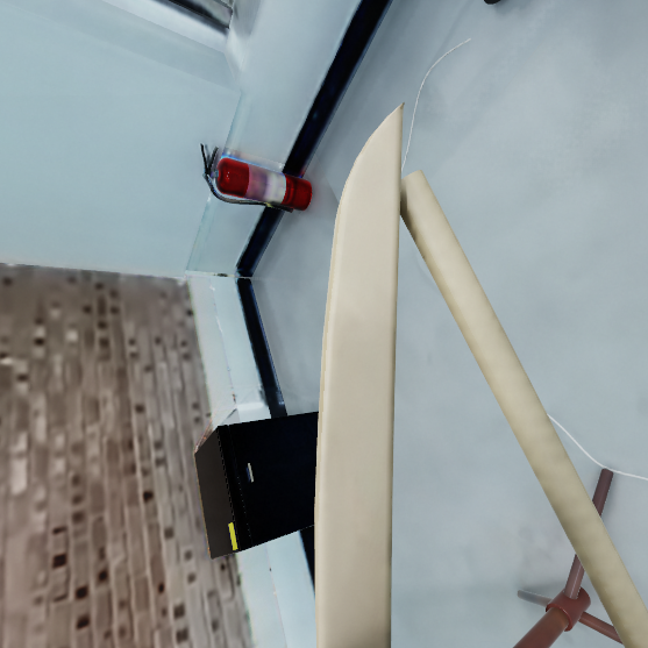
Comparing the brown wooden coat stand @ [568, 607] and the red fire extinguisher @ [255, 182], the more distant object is the red fire extinguisher.
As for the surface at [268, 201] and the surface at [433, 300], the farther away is the surface at [268, 201].
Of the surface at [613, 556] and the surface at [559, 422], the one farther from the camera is the surface at [559, 422].
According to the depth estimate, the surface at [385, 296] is 0.077 metres from the camera.
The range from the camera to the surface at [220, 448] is 1.243 metres.
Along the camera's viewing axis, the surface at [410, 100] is 1.209 metres out.
